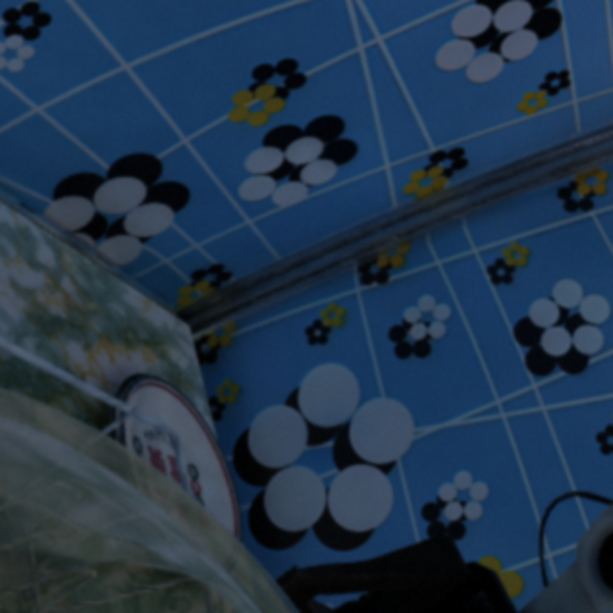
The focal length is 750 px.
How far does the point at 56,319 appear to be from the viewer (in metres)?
0.634

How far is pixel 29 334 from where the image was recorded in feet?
1.916

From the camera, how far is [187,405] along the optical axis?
740mm

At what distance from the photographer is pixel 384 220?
90.6 cm

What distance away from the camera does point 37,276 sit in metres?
0.633

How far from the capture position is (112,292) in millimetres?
761

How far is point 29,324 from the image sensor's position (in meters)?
0.590
